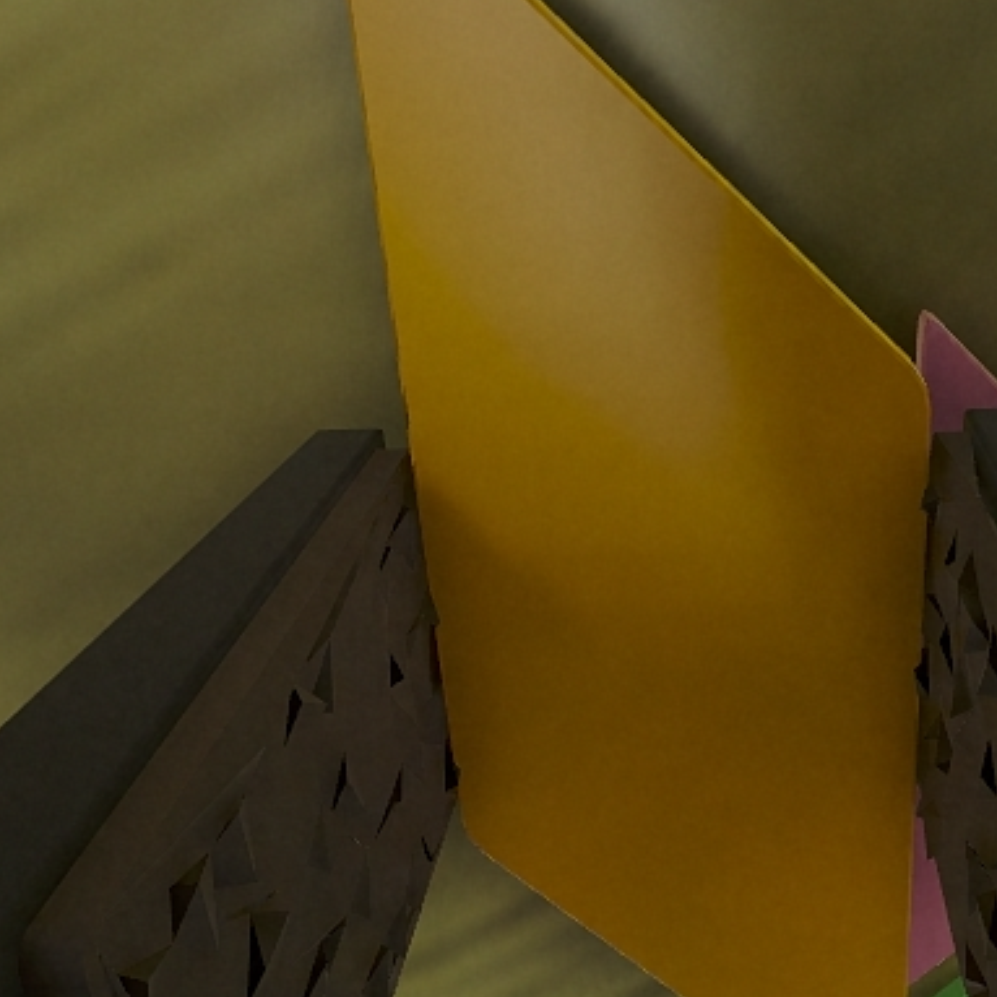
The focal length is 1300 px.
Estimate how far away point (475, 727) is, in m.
0.082
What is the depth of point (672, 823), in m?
0.085
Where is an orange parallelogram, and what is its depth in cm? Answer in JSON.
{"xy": [717, 685], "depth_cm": 8.0}
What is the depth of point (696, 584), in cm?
7.7
